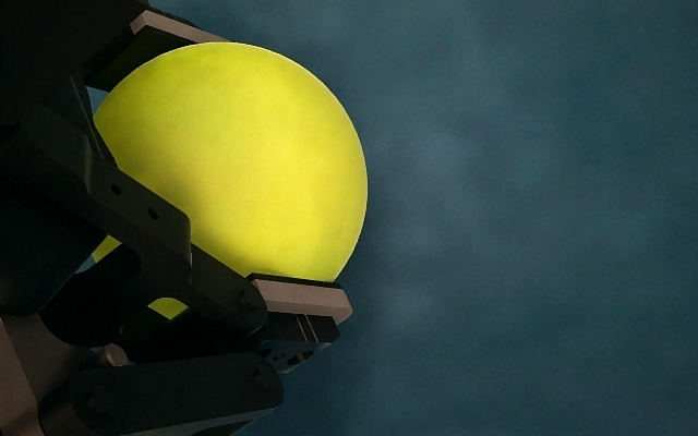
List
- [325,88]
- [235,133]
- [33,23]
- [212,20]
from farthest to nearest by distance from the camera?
[212,20] > [325,88] > [235,133] > [33,23]

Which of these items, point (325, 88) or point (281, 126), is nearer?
point (281, 126)

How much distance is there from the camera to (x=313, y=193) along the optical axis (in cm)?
28.1

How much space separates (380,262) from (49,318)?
0.382 feet

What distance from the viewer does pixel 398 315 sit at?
0.343 meters

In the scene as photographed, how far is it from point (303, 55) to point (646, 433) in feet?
0.465

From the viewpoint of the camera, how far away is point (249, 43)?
380 millimetres

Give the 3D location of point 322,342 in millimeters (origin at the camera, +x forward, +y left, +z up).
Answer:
(288, 6, -27)

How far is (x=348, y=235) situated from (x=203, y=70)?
49 mm

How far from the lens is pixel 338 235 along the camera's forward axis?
0.290 metres

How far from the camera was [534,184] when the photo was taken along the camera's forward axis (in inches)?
12.86

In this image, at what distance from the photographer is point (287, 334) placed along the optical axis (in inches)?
10.94

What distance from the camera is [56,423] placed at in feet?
0.677

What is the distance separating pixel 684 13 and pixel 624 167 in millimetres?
39

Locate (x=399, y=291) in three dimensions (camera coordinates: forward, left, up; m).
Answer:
(0.344, -0.013, -0.019)

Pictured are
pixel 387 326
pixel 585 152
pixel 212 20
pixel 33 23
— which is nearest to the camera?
pixel 33 23

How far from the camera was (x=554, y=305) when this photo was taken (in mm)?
320

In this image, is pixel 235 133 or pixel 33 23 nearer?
pixel 33 23

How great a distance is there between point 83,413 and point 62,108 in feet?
0.229

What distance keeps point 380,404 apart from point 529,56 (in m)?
0.098

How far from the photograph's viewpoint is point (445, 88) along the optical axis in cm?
34.4

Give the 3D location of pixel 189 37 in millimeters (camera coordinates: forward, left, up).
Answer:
(310, 38, 43)

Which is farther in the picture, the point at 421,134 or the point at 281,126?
the point at 421,134
